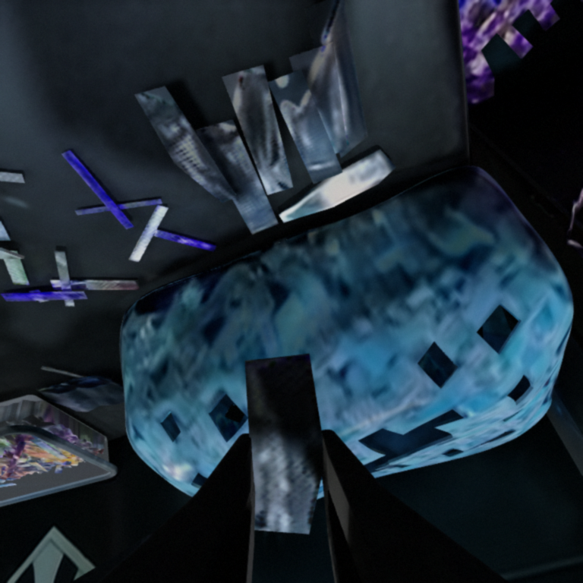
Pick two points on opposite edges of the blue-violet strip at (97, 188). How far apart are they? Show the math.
True size ≈ 4.2 cm
Edge pixels: (65, 151), (130, 227)
Apparent size = √((130 − 65)² + (227 − 151)²) = 100 px
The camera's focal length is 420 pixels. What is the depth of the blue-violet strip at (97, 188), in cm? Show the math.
Depth = focal length × true size / apparent size = 420 × 4.2 / 100 = 17.6 cm
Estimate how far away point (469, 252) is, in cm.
17.6
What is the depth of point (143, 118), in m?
0.17
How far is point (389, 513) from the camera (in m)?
0.07
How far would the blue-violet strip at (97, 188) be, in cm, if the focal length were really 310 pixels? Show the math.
Depth = focal length × true size / apparent size = 310 × 4.2 / 100 = 13.0 cm
